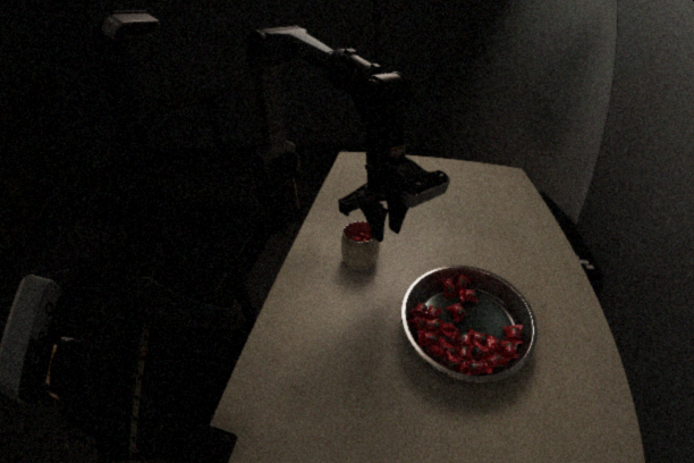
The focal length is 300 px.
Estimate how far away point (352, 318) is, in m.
0.494
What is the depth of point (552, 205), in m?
1.050
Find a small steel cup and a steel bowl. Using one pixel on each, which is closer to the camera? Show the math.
Small steel cup: pixel (355, 250), depth ~ 54.4 cm
Steel bowl: pixel (492, 313), depth ~ 46.9 cm
Compare the depths: 46.9 < 54.4
Answer: steel bowl
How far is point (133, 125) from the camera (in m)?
0.328
